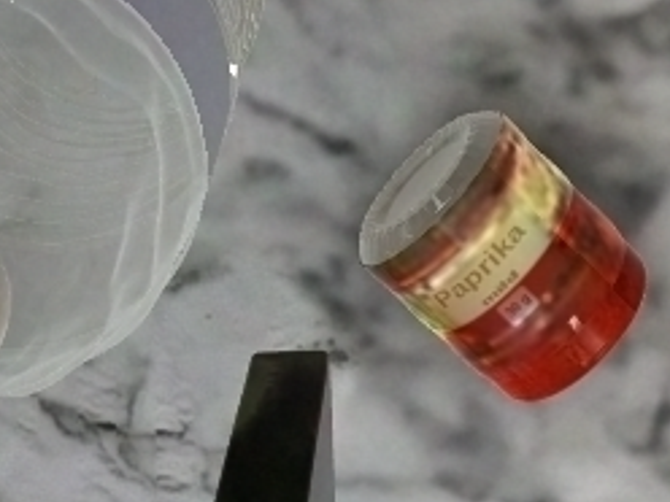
### The small jar at [455, 260] is how far from the camera? Tell me briefly.
Close to 13.6 inches.

### Tell me how far into the scene the spot at [576, 395] sits, measured from the camera. Tell me briefly.
It's about 16.0 inches away.

### Give me the range from the camera to the spot at [603, 268]. Tell me briefly.
Estimated at 13.9 inches.

### What's the distance to the spot at [420, 282] from the camera position? Tell me briefly.
It's roughly 13.8 inches from the lens.

### Distance between the small jar at [455, 260] and the spot at [595, 303] please
Tell me briefly.
Somewhere around 1.3 inches.

### Which one's further back, the spot at [182, 484] or the spot at [455, 311]? Tell me briefly.
That's the spot at [182, 484].

### From where this photo was taken, how far away is the spot at [276, 12]? Tell me briefly.
That's 14.7 inches.

### Distance of the spot at [595, 303] from the lens? Tell me briefly.
13.9 inches from the camera.

